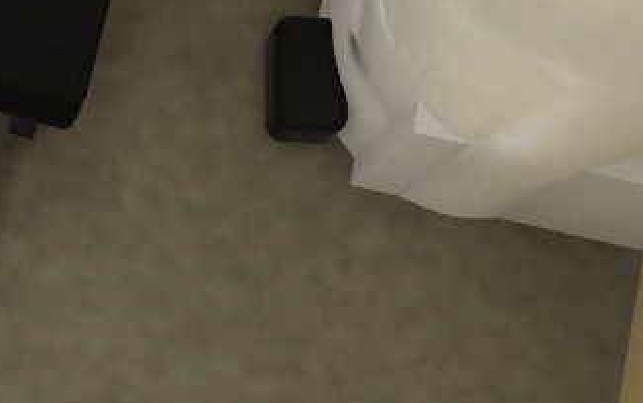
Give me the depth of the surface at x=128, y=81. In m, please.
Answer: The surface at x=128, y=81 sits about 3.88 meters away.
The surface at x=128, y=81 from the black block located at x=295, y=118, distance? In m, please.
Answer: ~0.47 meters
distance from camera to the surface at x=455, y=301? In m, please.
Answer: 3.98 meters or so.
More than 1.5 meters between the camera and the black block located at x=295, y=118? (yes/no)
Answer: Yes.
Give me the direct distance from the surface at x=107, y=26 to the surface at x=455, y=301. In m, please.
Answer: Somewhere around 1.20 meters.
